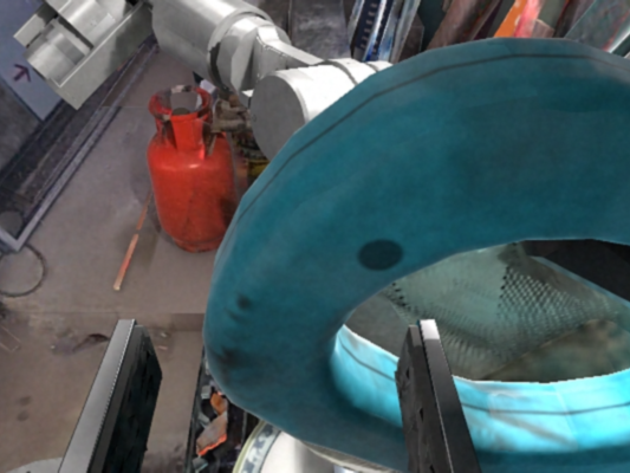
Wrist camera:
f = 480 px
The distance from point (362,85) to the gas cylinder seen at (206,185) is 154.1 cm.
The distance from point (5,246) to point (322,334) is 195.6 cm.
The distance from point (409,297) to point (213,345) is 10.9 cm.
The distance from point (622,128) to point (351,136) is 4.1 cm.
